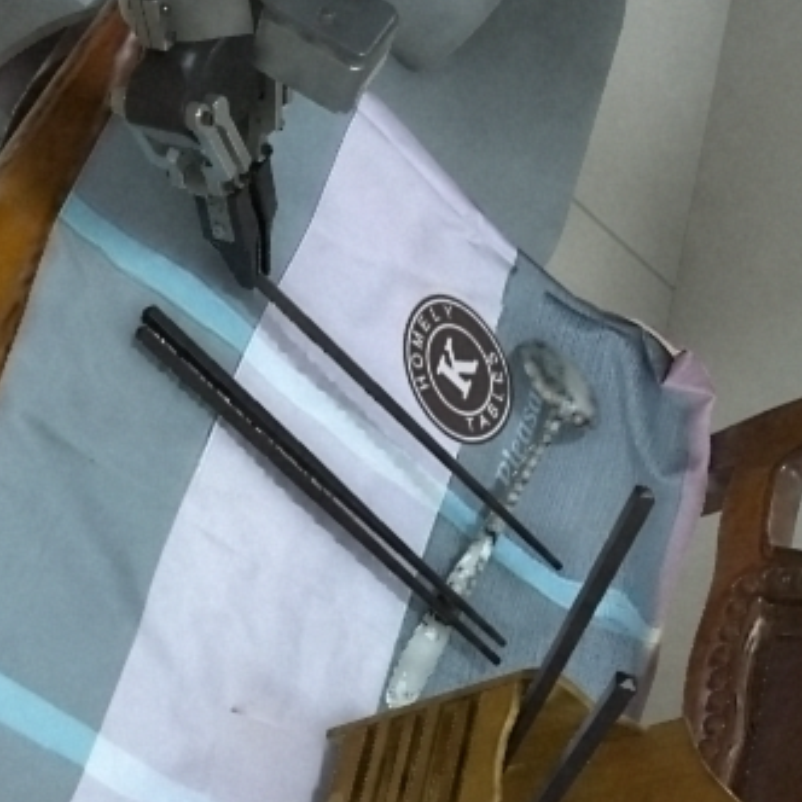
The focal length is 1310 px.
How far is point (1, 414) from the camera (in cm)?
51.3
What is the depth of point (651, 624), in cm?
73.9
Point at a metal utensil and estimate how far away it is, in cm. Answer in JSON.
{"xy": [544, 375], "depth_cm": 72.1}
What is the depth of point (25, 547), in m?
0.503
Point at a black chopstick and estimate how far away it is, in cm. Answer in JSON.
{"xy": [465, 474], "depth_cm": 65.5}
